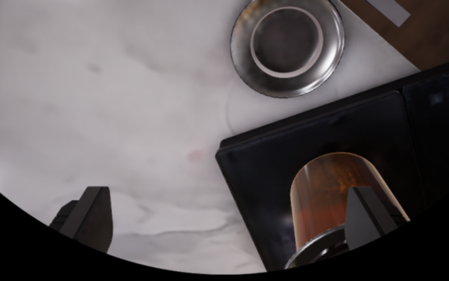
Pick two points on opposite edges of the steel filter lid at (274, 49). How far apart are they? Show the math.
Real size ≈ 7.2 cm
Edge pixels: (229, 49), (343, 49)
Size in pixels = 343 - 229 = 114 px
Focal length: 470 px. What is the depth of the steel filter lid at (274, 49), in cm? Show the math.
Depth = focal length * real size / size in pixels = 470 * 7.2 / 114 = 29.7 cm
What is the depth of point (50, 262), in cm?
1.7
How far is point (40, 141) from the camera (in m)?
0.339
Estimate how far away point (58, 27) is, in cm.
30.0
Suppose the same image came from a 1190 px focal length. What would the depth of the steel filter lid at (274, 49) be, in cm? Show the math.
Depth = focal length * real size / size in pixels = 1190 * 7.2 / 114 = 75.2 cm
